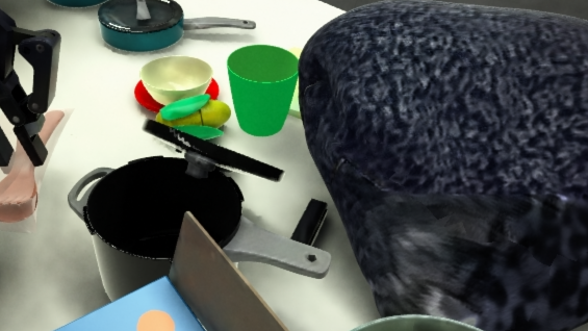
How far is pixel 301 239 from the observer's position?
488 mm

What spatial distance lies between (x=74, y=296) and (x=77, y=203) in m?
0.086

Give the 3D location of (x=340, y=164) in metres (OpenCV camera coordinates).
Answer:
(0.037, 0.000, 0.438)

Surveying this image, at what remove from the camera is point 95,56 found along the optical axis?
28.44 inches

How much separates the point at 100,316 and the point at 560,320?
1.077 feet

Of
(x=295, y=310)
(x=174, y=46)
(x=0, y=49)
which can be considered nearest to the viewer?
(x=0, y=49)

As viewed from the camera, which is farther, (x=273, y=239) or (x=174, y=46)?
(x=174, y=46)

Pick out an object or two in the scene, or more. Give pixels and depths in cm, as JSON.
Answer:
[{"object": "green cup", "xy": [264, 80], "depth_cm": 63.9}, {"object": "small cream bowl", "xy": [175, 85], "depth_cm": 66.7}, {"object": "black pot lid", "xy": [194, 148], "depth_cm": 39.8}]

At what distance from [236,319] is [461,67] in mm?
303

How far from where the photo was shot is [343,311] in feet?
1.502

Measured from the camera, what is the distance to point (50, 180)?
54.6 centimetres

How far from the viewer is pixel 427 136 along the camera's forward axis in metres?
0.415

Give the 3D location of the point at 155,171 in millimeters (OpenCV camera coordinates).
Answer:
(-114, 5, 463)

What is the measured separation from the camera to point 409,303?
1.353ft

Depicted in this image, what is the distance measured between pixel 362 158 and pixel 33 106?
0.822 feet

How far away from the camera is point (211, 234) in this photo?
50.1cm

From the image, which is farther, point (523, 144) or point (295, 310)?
point (295, 310)

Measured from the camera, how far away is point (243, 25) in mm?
771
